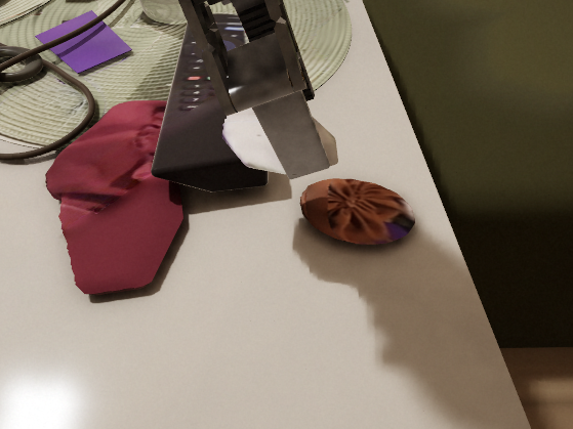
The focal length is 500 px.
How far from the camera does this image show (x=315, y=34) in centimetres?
46.9

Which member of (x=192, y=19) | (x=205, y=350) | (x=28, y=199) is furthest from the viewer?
(x=28, y=199)

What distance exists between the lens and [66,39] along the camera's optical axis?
0.43 metres

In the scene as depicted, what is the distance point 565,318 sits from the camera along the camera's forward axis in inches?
36.82

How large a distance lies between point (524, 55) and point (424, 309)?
2.491ft

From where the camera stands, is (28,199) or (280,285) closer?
(280,285)

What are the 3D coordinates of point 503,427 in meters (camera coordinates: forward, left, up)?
(0.247, -0.103, -0.101)

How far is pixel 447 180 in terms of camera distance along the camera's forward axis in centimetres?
69.5

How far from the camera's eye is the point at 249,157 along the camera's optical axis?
0.826 feet

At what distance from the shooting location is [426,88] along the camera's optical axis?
0.82m

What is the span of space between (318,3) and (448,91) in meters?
0.39

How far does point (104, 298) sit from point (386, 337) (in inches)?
6.33

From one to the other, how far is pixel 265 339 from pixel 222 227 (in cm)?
8.2

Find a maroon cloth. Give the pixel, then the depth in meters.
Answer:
(106, 167), 0.332 meters

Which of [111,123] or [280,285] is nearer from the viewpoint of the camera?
[280,285]

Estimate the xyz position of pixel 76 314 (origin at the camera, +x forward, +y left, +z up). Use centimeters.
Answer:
(27.6, 11.9, -5.7)

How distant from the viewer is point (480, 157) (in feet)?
2.37

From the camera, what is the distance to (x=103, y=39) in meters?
0.45

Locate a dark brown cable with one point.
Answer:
[28, 154]

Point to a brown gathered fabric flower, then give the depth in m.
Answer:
(333, 205), 0.321 m
